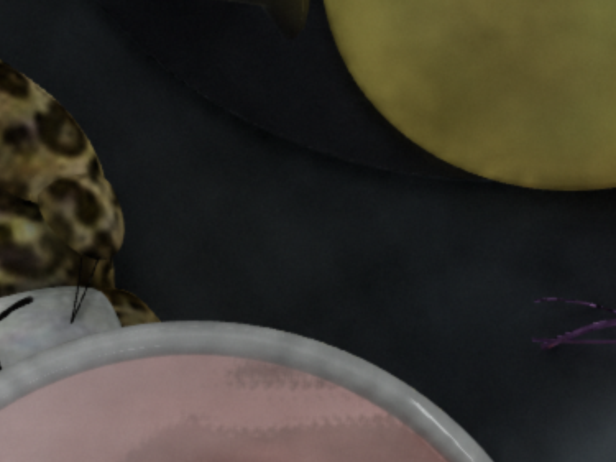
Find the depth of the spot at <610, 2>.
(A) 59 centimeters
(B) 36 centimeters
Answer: (B)
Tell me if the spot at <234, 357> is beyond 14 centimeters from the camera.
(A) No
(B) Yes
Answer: (B)
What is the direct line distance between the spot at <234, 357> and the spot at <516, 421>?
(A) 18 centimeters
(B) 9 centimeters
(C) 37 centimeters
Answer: (B)
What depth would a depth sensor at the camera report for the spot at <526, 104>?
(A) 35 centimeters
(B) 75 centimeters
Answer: (A)
